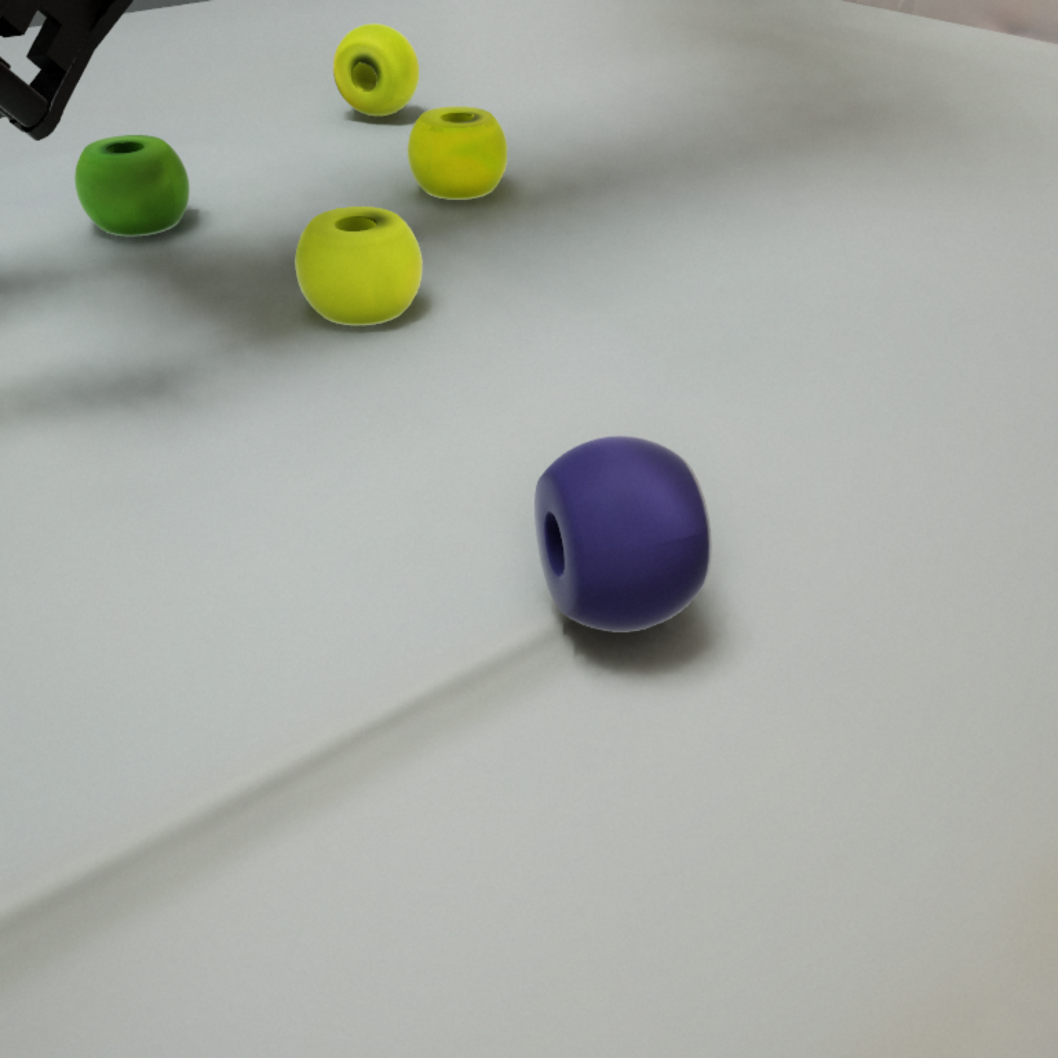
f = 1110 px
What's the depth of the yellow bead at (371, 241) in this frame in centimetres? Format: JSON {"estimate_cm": 23.9}
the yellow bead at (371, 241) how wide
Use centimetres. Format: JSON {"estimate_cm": 2.8}
